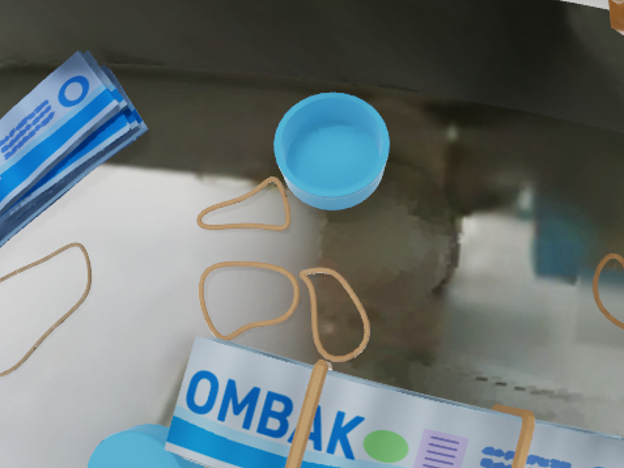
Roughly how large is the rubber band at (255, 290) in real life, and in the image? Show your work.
Actual span ≈ 3.0 cm
Opposite edges: (201, 309), (294, 277)
Apparent span = √((294 - 201)² + (309 - 277)²) = 98 px
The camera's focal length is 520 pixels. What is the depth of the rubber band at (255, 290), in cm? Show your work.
Depth = focal length × actual span / apparent span = 520 × 3.0 / 98 = 15.9 cm
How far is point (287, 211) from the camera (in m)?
0.159
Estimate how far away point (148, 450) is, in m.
0.128
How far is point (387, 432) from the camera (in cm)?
11.3
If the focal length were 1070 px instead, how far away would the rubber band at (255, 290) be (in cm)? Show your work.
Depth = focal length × actual span / apparent span = 1070 × 3.0 / 98 = 32.8 cm
